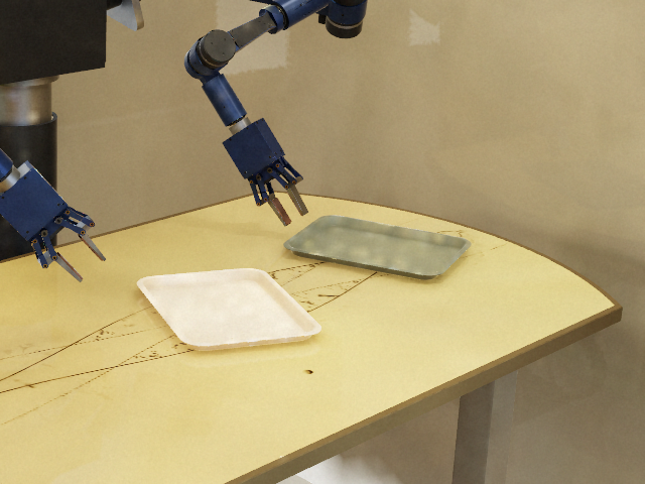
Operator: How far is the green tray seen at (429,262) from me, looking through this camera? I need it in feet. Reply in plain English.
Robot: Looking through the camera, the green tray seen at (429,262) is about 9.1 ft away.
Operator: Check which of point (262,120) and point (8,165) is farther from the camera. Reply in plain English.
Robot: Depth comparison of point (262,120) and point (8,165): the farther is point (262,120).
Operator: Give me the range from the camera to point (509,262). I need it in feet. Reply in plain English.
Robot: The estimated depth of point (509,262) from the camera is 9.2 ft.
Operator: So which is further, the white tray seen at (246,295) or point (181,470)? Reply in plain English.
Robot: Out of the white tray seen at (246,295) and point (181,470), the one further from the camera is the white tray seen at (246,295).
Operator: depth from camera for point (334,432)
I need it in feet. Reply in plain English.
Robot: The depth of point (334,432) is 6.9 ft.
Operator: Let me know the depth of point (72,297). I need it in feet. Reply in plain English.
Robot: The depth of point (72,297) is 8.3 ft.
